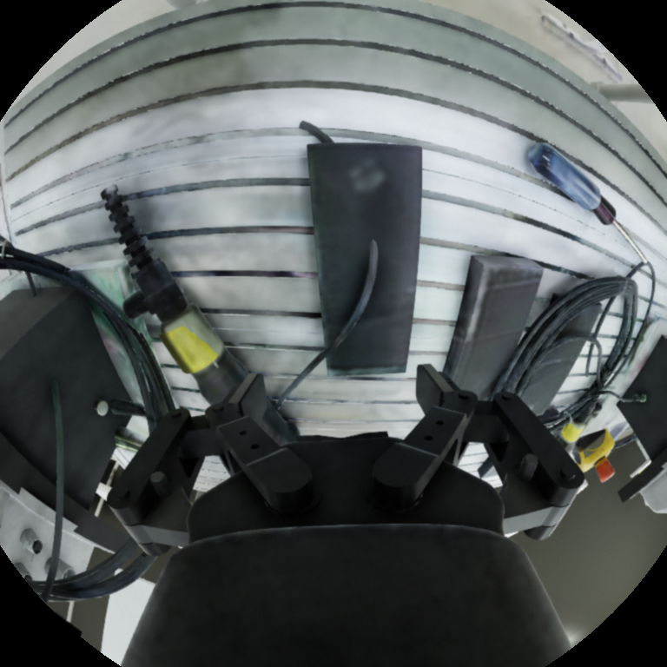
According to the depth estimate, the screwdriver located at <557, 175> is 10.8 cm from the camera.
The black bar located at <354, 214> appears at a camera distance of 13.3 cm.
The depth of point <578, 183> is 10.6 cm.
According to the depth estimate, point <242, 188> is 13.9 cm from the camera.
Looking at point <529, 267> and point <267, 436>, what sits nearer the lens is point <267, 436>.
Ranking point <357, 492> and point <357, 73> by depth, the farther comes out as point <357, 73>.
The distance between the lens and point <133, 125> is 10.4 cm.
